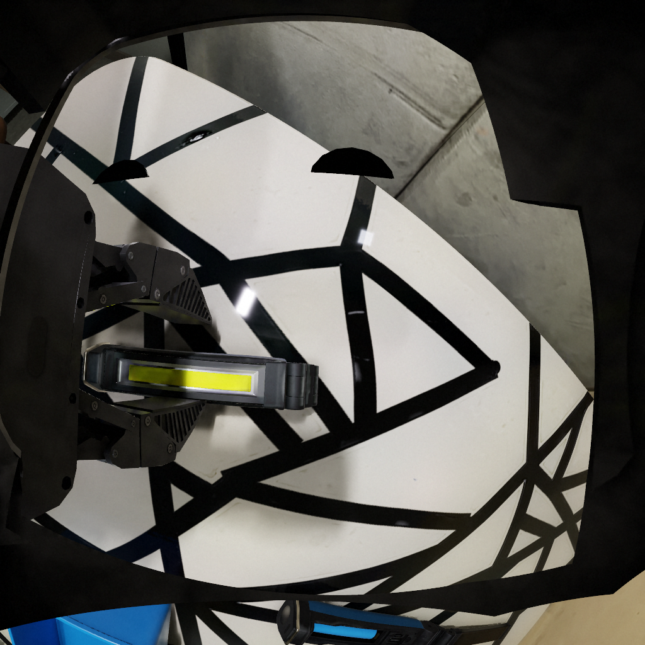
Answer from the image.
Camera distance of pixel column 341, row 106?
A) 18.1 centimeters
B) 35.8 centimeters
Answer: B
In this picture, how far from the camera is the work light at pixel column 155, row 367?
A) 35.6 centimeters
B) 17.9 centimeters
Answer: B
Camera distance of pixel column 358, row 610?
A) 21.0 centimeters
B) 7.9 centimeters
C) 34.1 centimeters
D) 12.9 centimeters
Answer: A
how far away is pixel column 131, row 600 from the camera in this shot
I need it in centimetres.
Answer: 0.9 centimeters
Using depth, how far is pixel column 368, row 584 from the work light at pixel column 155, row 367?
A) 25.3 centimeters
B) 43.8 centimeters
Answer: A
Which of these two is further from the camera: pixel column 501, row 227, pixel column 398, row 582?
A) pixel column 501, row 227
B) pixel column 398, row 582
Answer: A
